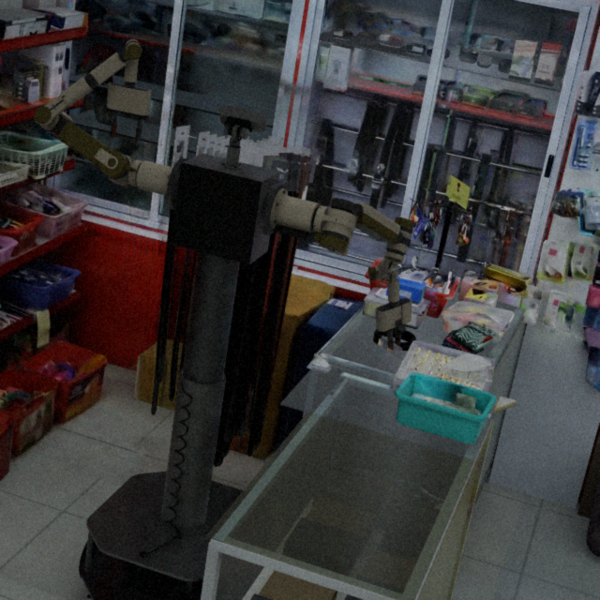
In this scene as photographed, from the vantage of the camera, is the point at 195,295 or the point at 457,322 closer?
the point at 195,295

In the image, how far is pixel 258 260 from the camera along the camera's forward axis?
14.048ft

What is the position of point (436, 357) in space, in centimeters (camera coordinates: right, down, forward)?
(49.8, 21.0, 418.2)

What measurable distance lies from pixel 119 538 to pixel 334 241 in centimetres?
128.3

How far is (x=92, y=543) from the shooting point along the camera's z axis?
3.979 meters

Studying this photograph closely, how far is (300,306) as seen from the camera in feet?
16.932

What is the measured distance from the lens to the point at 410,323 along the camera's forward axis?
457.4 centimetres

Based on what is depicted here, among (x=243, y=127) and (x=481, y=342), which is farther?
(x=481, y=342)

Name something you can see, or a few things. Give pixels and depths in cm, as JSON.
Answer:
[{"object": "teal basket", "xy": [456, 409], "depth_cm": 380.4}, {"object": "green patterned cloth", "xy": [471, 340], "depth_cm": 436.3}]

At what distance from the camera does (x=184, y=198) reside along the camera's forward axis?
3577 millimetres

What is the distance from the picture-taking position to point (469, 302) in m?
4.736

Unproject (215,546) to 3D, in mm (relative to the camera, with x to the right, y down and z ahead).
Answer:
(-221, 641, 2987)

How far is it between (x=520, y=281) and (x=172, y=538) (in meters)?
1.972

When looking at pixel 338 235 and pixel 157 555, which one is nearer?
pixel 338 235

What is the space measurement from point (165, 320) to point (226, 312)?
1.084 meters

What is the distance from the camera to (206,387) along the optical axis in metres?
3.774

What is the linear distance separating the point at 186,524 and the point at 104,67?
1.569 metres

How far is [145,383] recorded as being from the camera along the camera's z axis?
18.414ft
